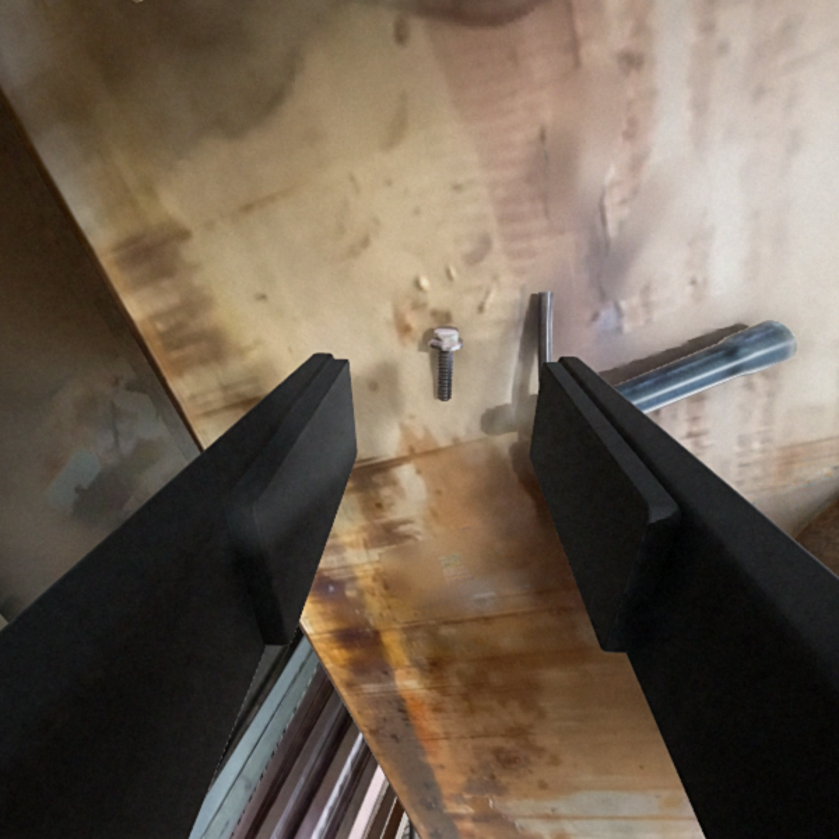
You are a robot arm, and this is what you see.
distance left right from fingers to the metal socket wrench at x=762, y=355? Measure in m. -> 0.097 m right
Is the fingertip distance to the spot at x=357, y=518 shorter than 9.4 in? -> yes
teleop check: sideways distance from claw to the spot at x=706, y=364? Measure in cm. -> 8.1 cm right
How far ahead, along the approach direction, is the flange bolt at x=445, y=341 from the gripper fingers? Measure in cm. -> approximately 5.6 cm
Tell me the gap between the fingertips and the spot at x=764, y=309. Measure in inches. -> approximately 4.7 in
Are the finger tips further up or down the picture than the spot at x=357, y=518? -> up
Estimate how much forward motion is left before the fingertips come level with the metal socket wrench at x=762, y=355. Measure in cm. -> approximately 4.0 cm
